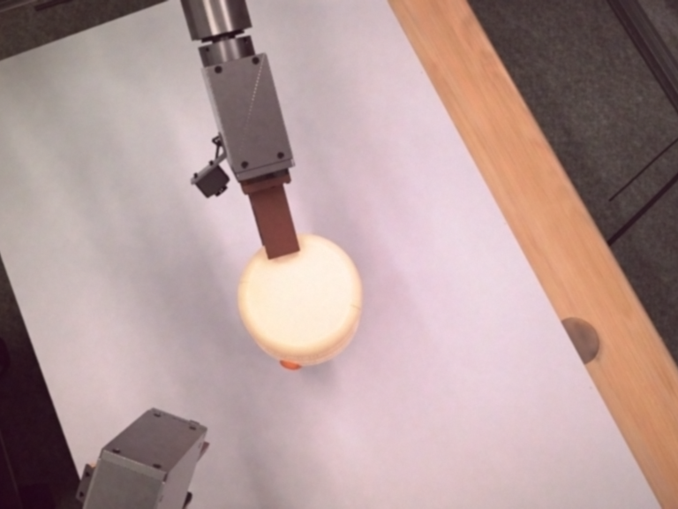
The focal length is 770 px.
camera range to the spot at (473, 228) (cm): 82.8
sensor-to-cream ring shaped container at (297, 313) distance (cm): 62.5
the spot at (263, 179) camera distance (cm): 59.3
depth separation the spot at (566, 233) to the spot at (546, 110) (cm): 73.7
